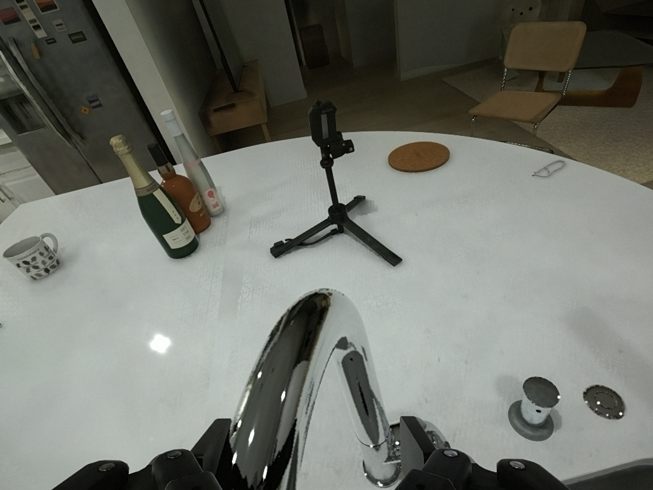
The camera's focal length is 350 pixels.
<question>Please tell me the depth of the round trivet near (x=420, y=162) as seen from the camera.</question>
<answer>101.6 centimetres</answer>
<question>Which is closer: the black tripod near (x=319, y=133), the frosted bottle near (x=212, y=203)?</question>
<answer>The black tripod</answer>
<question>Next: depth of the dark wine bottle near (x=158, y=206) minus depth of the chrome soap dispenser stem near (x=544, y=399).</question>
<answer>41.4 centimetres</answer>
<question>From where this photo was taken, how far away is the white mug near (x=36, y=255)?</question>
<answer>93.6 centimetres</answer>
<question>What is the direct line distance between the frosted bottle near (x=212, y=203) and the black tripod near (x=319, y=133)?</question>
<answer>46.6 centimetres</answer>
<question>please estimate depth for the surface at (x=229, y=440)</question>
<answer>12.8 centimetres</answer>
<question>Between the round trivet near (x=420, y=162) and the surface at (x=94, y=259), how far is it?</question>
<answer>98.1 centimetres</answer>
